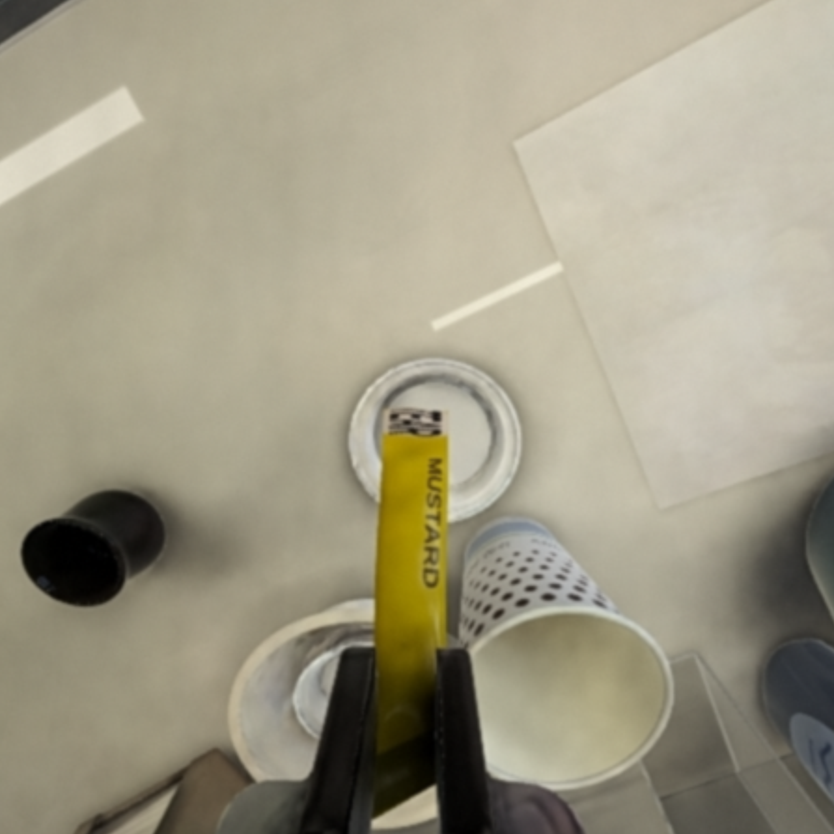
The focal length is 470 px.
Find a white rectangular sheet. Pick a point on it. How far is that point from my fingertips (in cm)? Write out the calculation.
Where the fingertips would meet: at (405, 687), depth ≈ 9.9 cm
White rectangular sheet: at (790, 236), depth ≈ 24.4 cm
Ahead = object depth − fingertip depth = 24.4 − 9.9 = 14.5 cm
Right of the fingertips ≈ 19.4 cm
Down from the fingertips ≈ -15.7 cm
Total distance = √(ahead² + right² + down²) = √(14.5² + 19.4² + (-15.7)²) = 28.9 cm
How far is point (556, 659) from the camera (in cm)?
25.2
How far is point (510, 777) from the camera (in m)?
0.196
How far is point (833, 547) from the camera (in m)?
0.247
